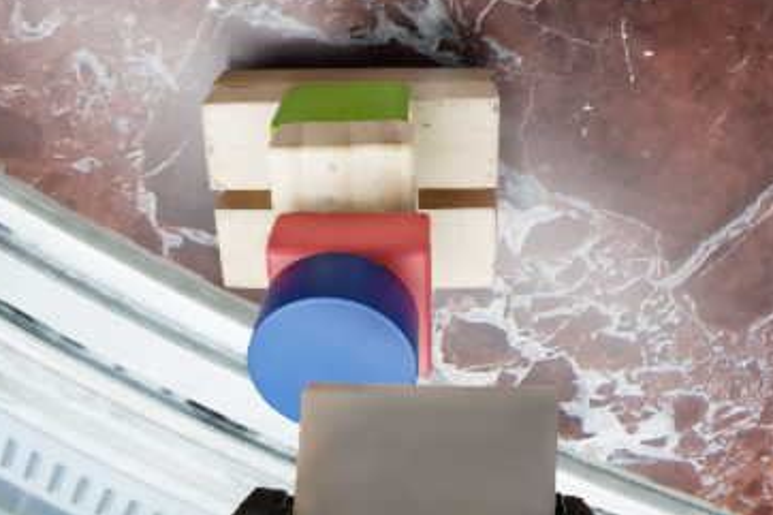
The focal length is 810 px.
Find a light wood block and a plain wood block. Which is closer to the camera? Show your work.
Light wood block: at (297, 163), depth ≈ 15.6 cm
Plain wood block: at (408, 77), depth ≈ 21.4 cm
Depths: 15.6 < 21.4
Answer: light wood block
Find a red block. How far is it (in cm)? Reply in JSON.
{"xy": [374, 231], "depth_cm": 15.1}
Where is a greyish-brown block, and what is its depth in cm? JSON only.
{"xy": [381, 462], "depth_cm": 8.7}
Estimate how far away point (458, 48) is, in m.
0.22
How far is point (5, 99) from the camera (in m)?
0.23
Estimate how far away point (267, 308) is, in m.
0.14
